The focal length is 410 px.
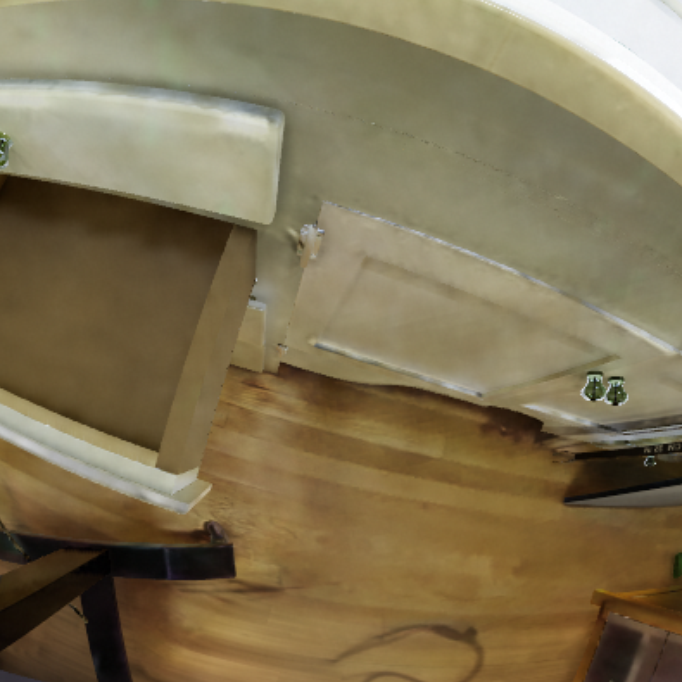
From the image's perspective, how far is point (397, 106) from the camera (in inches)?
7.03

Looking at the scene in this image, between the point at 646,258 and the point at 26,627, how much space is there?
29.82 inches

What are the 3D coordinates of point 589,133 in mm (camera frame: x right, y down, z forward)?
(124, -100, 156)

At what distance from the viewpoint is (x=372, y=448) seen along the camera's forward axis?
3.124 feet

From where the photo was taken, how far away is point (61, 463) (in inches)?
9.49

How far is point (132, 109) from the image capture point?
0.186 meters

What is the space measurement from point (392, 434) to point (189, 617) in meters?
0.677

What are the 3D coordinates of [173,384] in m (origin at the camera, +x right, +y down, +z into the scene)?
(-0.175, 0.046, 0.398)

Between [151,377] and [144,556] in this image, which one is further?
[144,556]

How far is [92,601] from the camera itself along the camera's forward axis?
2.073ft

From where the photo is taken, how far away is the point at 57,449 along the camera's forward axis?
25.2 cm

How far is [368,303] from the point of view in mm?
434

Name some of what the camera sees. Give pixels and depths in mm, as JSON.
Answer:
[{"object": "cabinet door", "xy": [665, 378], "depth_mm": 407}, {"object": "topmost drawer", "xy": [168, 135], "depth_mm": 207}]

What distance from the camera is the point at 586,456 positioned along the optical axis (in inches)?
33.75

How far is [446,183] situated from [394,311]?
0.221 meters

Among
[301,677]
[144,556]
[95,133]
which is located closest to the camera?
[95,133]

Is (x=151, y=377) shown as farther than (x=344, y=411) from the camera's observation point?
No

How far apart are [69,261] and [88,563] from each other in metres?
0.540
